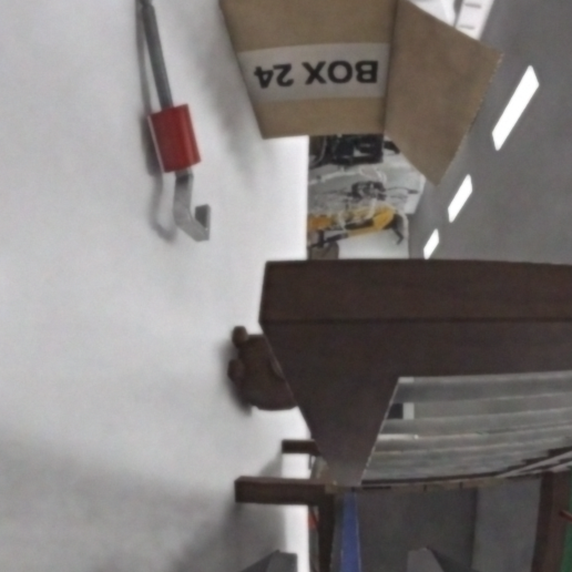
Q1. Tell me the distance between the camera and the red grey hooked rod at 166,134. Reply in plain English.
A1. The distance between the lens and the red grey hooked rod at 166,134 is 4.7 in.

Q2. closer to camera: the cardboard box at 366,60 or the spot at 437,180? Reply in plain English.
A2. Comparing the cardboard box at 366,60 and the spot at 437,180, the smaller distance from the camera belongs to the cardboard box at 366,60.

Q3. In the actual world, the cardboard box at 366,60 is how far from the red grey hooked rod at 166,134? Reply in plain English.
A3. distance from the cardboard box at 366,60 to the red grey hooked rod at 166,134 is roughly 6.4 in

Q4. If you stretched a string from the hutch at 359,320 straight to the spot at 543,455, how long would it be? Reply in plain English.
A4. The hutch at 359,320 and the spot at 543,455 sit about 5.4 in from each other.

